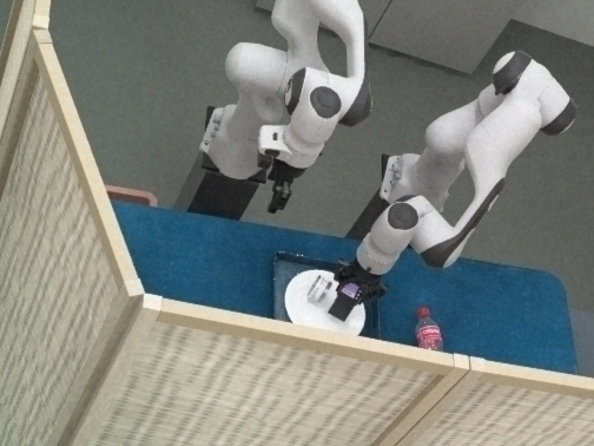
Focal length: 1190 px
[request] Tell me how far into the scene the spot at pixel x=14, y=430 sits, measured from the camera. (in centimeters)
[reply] 211
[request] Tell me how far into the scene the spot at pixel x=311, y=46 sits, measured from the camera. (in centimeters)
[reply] 279
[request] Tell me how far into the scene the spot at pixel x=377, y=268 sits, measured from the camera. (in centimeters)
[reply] 266
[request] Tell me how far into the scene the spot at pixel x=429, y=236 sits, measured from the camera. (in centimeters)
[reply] 262
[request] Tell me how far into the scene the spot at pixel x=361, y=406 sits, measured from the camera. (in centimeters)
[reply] 177
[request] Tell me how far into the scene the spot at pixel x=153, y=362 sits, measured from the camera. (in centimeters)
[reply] 166
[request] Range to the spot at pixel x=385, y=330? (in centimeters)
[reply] 295
